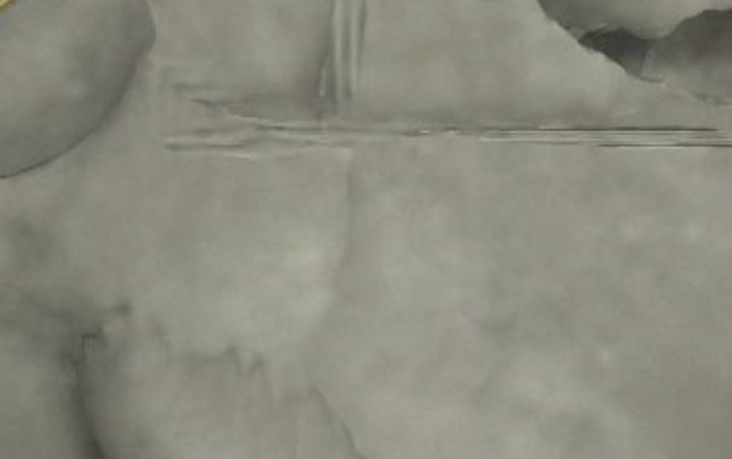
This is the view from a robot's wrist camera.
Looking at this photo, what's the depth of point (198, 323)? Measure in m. Approx. 0.09 m.
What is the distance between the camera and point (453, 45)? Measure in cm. Approx. 10 cm.
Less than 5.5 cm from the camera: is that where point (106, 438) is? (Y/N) N.
